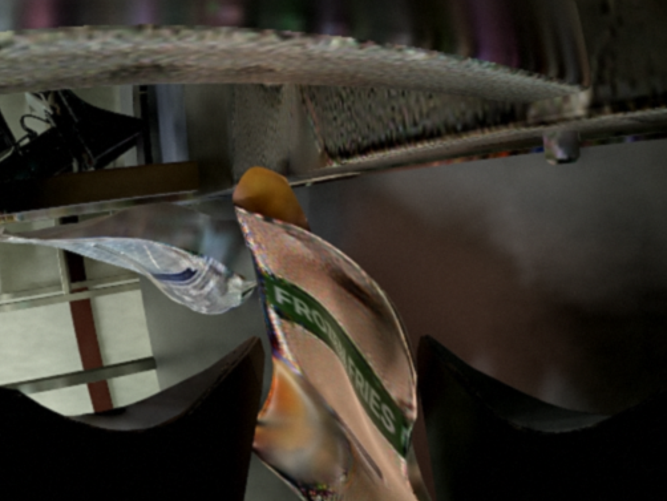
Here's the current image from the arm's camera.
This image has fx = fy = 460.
Input: Of the spot at pixel x=641, y=245 and the spot at pixel x=152, y=320, which sits deeper in the scene?
Output: the spot at pixel x=152, y=320
Input: Which has the larger distance to the camera, the spot at pixel x=245, y=266 or the spot at pixel x=502, y=370?
Output: the spot at pixel x=245, y=266
Input: For my depth test, please say which of the spot at pixel x=453, y=205 and the spot at pixel x=658, y=290 is the farther object.
Output: the spot at pixel x=453, y=205
Input: what is distance of the spot at pixel x=522, y=89 to the camera
Answer in centimetres.
Output: 9.0 centimeters
Input: What's the straight distance from the spot at pixel x=641, y=245 over to the spot at pixel x=152, y=320? Answer in centimetres.
Output: 88.7 centimeters
Input: So how far is the spot at pixel x=658, y=290 from the spot at pixel x=453, y=205? Answer in centimetres.
Output: 7.8 centimeters
Input: How far off is the spot at pixel x=522, y=89 from the spot at pixel x=245, y=266? Answer in centimetres.
Output: 25.7 centimeters
